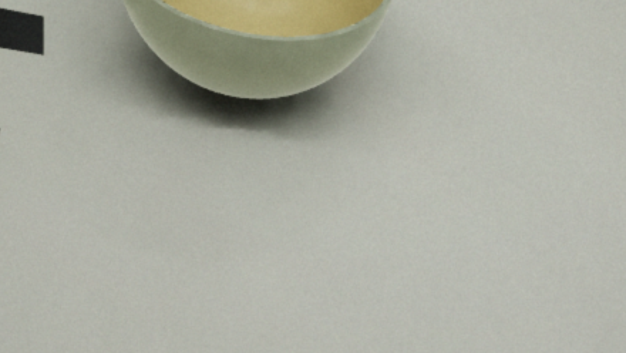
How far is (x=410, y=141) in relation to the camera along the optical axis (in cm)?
36.5

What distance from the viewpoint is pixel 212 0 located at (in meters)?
0.39

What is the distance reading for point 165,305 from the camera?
0.996 ft

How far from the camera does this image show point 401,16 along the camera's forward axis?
1.352ft

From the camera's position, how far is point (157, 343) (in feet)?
0.97

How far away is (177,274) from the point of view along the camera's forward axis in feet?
1.02

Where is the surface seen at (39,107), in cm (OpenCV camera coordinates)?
(-7.6, -1.9, 34.9)

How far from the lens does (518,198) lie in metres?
0.35

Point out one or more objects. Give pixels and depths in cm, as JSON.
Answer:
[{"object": "pale hemisphere", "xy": [295, 22], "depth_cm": 38.5}]

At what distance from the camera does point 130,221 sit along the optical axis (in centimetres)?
32.2
